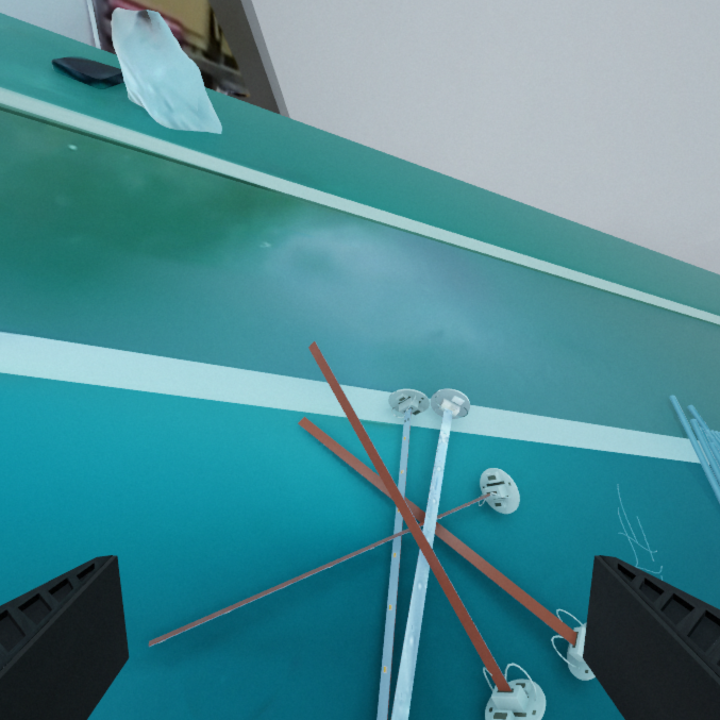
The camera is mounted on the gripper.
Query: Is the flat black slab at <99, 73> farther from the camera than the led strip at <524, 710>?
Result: Yes.
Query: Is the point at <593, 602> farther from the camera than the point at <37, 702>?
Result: Yes.
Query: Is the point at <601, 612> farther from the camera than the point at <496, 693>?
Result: No.
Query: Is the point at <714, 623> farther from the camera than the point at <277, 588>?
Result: No.
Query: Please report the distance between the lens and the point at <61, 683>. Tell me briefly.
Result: Looking through the camera, the point at <61, 683> is about 63 mm away.
